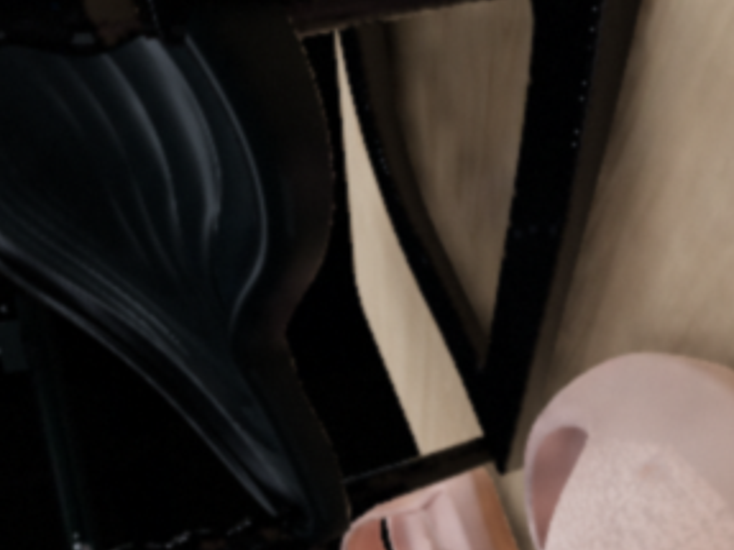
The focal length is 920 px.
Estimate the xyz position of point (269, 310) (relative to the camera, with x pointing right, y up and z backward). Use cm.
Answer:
(-2.5, -1.0, -25.3)

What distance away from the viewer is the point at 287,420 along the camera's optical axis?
0.311 metres

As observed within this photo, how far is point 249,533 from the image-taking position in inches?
15.20

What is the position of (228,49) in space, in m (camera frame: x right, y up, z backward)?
(-0.025, 0.042, -0.190)

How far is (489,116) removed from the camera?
33.3 cm

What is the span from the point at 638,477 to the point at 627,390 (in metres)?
0.032

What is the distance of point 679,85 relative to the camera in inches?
7.96

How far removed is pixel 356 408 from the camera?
5.124ft

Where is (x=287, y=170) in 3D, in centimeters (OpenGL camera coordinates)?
(-1.5, 2.1, -20.1)

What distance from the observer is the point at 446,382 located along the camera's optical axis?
52.9 cm

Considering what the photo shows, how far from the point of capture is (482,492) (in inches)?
18.24

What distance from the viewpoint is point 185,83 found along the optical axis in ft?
0.754

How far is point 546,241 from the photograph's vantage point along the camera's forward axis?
280mm
